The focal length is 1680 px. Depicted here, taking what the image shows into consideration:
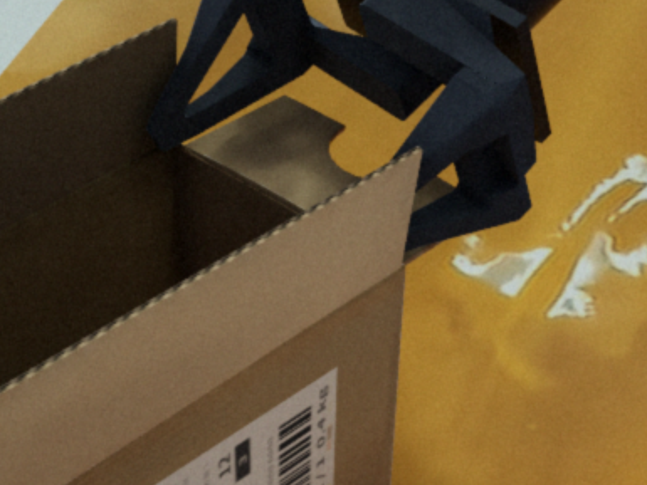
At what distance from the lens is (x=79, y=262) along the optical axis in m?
0.626

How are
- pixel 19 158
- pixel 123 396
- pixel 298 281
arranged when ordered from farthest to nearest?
pixel 19 158
pixel 298 281
pixel 123 396

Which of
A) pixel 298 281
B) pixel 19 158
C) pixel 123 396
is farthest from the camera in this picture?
pixel 19 158

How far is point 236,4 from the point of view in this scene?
602 millimetres

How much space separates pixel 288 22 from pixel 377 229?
117 millimetres

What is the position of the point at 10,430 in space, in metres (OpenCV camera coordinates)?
(-0.087, 0.052, 0.468)

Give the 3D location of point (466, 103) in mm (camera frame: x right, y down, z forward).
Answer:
(47, -46, 546)

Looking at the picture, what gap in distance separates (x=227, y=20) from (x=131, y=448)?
168 mm

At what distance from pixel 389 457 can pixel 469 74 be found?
0.168 m

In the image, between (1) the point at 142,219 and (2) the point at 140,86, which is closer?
(2) the point at 140,86

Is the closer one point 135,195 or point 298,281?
point 298,281

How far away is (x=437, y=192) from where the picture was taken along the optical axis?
0.626 m

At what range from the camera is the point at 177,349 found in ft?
1.657

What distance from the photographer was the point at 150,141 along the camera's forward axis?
620 millimetres

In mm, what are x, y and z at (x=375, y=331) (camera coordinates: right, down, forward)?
(18, 31, 587)

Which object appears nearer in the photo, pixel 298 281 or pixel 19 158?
pixel 298 281

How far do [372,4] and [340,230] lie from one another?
0.091 meters

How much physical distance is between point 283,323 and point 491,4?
13.0 cm

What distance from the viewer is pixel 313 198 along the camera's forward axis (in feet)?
2.009

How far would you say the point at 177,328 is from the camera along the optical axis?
498 mm

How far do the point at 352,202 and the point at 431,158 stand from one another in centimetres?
3.7

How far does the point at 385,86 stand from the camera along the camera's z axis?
616mm

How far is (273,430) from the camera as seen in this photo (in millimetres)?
573
